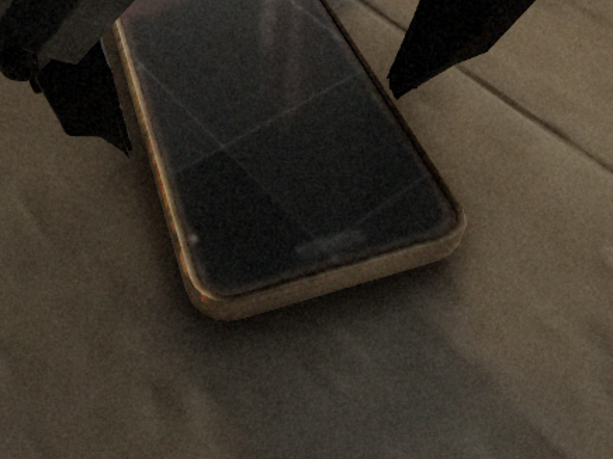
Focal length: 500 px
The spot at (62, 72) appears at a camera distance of 0.09 meters.
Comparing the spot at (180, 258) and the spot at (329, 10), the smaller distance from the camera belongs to the spot at (180, 258).
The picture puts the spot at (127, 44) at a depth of 0.16 meters.
